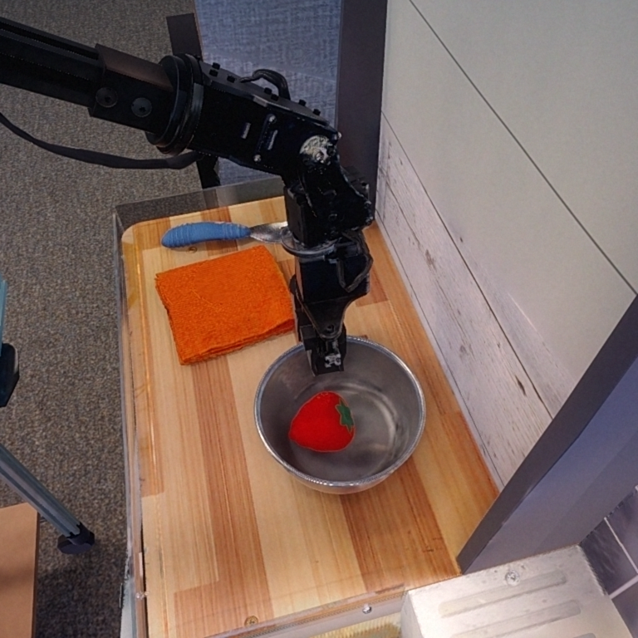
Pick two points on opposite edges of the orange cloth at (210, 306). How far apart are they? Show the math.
Physical size: about 10.6 cm
Edges: (169, 320), (287, 283)
Size in pixels = sqrt((287 - 169)^2 + (320 - 283)^2) = 124 px
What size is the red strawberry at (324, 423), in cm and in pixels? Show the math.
Physical size: about 4.2 cm
Edges: (301, 407), (351, 441)
Size in pixels = sqrt((351 - 301)^2 + (441 - 407)^2) = 60 px
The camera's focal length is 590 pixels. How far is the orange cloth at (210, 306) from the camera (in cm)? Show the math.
Depth = focal length * physical size / size in pixels = 590 * 10.6 / 124 = 50.4 cm
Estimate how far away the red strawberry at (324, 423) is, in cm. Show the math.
Depth = focal length * physical size / size in pixels = 590 * 4.2 / 60 = 41.3 cm
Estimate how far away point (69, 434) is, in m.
1.03
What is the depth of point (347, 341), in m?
0.44
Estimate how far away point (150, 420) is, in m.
0.45
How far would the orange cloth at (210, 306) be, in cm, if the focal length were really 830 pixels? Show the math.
Depth = focal length * physical size / size in pixels = 830 * 10.6 / 124 = 71.0 cm
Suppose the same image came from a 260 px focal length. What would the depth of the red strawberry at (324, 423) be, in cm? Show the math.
Depth = focal length * physical size / size in pixels = 260 * 4.2 / 60 = 18.2 cm
